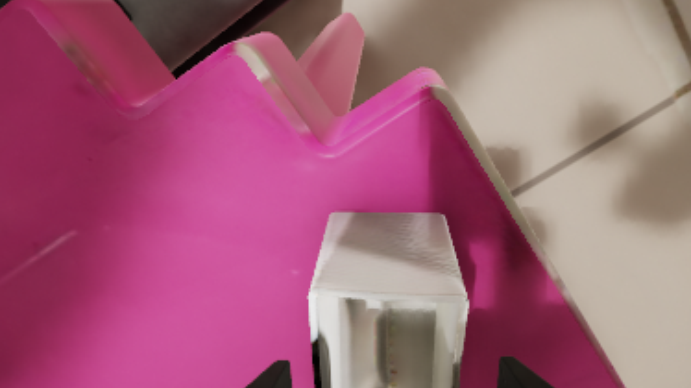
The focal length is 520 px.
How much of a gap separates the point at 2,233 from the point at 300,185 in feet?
0.280

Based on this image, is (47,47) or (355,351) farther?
(355,351)

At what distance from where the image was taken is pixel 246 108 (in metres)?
0.135

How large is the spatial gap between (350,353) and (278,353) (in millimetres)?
23

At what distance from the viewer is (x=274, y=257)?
150 mm

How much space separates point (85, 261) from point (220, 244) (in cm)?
4.0

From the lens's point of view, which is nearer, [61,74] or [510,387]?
[510,387]

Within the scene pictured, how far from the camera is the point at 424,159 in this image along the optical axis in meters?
0.136

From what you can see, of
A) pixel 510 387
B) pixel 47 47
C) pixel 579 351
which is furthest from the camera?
pixel 579 351

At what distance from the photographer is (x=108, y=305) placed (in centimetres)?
16.0

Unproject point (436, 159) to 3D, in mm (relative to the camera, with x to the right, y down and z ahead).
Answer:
(25, -9, 136)

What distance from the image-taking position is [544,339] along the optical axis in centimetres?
15.4

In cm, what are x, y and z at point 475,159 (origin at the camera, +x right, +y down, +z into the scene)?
(3.5, -0.9, 13.5)

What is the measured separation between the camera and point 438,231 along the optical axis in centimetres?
12.8

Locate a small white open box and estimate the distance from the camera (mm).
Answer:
(377, 364), 157 mm

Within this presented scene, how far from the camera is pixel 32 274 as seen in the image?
0.157 m

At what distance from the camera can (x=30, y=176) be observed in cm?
14.6

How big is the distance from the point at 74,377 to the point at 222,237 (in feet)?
0.235
